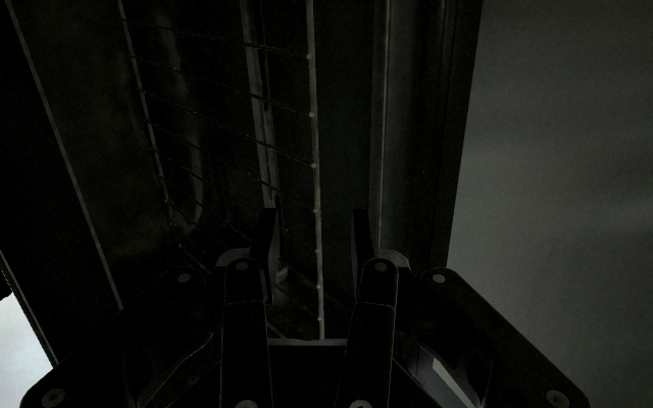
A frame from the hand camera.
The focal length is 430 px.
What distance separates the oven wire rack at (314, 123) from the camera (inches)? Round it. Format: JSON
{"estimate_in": 7}
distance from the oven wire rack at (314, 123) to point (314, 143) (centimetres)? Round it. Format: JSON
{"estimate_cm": 1}
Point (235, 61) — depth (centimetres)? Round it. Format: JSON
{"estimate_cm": 32}
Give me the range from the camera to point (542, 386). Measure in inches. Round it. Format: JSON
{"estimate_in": 4}
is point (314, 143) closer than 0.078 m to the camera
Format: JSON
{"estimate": false}
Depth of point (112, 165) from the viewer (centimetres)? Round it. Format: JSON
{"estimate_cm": 35}
